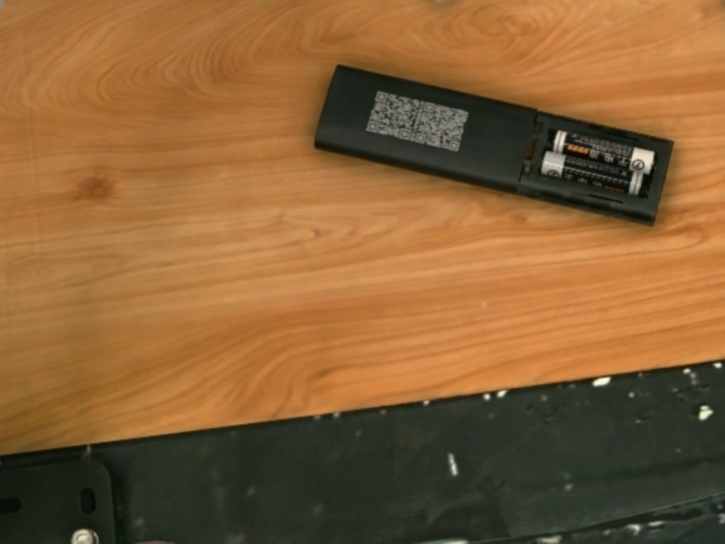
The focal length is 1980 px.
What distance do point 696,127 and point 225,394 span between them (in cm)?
23.5

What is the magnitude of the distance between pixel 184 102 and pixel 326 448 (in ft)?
0.568

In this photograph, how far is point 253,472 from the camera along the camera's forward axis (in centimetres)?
82.4

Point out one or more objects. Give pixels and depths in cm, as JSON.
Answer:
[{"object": "black remote control", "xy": [487, 129], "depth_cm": 85.4}]

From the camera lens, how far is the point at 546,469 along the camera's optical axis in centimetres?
81.7

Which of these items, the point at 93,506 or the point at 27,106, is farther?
the point at 27,106

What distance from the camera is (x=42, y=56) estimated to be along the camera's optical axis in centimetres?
89.6

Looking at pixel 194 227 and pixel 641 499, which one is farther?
pixel 194 227

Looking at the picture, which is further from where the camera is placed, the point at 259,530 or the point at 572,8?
the point at 572,8

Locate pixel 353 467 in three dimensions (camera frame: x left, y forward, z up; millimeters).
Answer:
(4, 822, -81)

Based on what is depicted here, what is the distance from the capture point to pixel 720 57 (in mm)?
876

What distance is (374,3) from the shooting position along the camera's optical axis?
0.895 meters

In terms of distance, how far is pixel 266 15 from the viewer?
896mm

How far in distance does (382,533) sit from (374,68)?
21.0cm

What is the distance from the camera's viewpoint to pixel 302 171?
2.853 ft

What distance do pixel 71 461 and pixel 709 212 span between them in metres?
0.290

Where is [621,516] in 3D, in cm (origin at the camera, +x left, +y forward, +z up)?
(-10.5, 80.9, -10.0)

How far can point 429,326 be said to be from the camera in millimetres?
843
